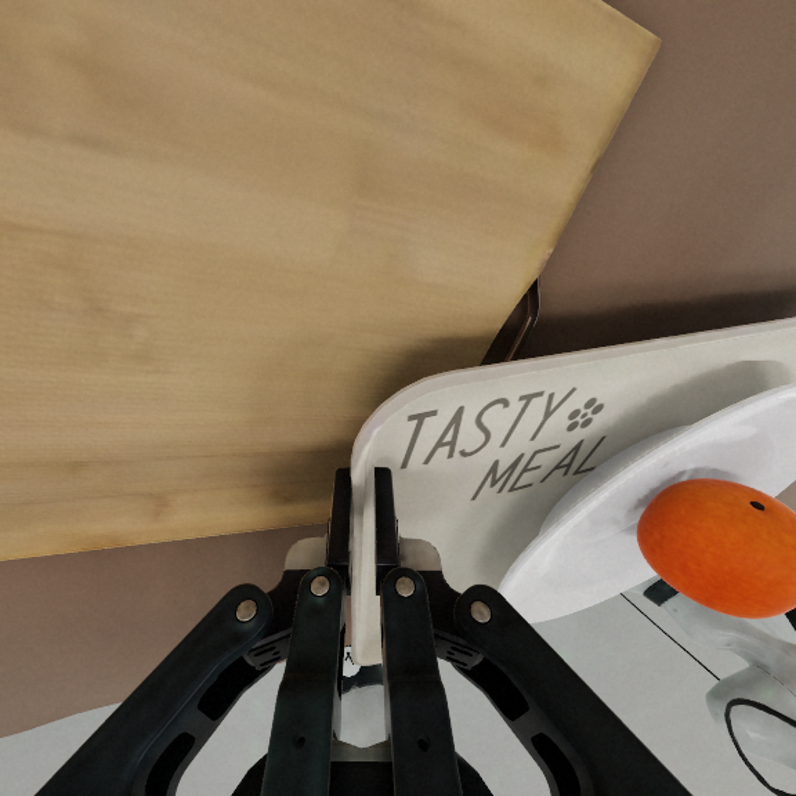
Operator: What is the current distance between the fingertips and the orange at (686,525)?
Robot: 19.7 cm
